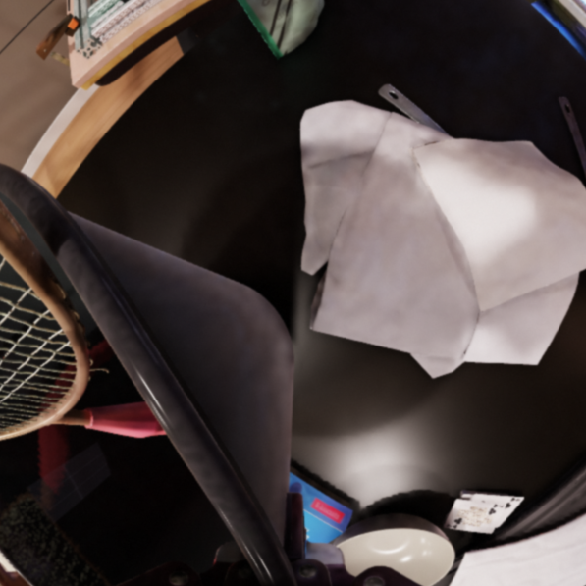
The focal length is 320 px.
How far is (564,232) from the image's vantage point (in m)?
0.215

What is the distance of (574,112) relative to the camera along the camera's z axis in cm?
24.0

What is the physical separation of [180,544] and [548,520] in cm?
47.2

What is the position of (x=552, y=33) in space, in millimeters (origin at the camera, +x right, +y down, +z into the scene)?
(360, -358, 227)

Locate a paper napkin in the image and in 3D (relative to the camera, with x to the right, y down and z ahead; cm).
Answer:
(528,209), at (21.5, -7.5, 22.8)

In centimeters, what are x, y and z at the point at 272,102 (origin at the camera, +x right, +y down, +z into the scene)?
(-2.4, -21.8, 32.0)

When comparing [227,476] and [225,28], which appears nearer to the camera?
[227,476]

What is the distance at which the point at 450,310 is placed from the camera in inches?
10.71

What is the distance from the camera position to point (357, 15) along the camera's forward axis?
28.6cm

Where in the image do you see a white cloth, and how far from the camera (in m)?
(491, 574), 0.261 m

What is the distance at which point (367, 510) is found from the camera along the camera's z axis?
340 mm

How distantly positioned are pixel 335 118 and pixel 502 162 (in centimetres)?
17.2

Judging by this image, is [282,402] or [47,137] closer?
[282,402]

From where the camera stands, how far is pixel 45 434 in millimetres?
203

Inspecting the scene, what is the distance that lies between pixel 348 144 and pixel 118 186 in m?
0.305

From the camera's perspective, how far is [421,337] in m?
0.286

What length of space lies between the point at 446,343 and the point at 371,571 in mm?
252

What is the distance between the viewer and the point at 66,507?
0.175 metres

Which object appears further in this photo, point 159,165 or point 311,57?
point 159,165
